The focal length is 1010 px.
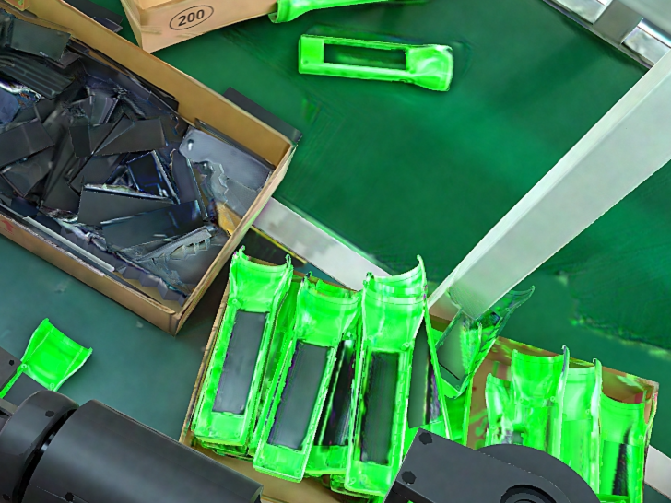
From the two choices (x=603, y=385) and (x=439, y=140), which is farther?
(x=439, y=140)

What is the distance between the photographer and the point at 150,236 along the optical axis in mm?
944

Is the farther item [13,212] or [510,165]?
[510,165]

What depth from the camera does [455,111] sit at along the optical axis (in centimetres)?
110.8

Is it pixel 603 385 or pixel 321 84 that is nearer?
pixel 603 385

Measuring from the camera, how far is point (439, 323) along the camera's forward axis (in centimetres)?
92.8

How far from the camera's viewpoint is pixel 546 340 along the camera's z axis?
104.0 cm

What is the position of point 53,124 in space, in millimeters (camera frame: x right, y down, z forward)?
(-271, -122, 963)

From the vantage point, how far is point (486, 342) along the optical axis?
913mm

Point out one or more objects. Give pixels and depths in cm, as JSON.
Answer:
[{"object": "green housing", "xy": [49, 356], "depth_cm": 91.7}, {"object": "cardboard box", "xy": [112, 48], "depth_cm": 97.0}]

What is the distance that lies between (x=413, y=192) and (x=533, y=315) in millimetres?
179

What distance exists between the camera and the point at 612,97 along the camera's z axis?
3.801 feet

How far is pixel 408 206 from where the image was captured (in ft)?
3.470

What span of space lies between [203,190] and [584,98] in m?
0.455

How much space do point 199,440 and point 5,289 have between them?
23.2 cm

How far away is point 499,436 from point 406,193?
0.954ft

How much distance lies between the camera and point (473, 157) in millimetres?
1094

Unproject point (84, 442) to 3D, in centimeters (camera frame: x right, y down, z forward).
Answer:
(-11.6, 8.8, 46.2)
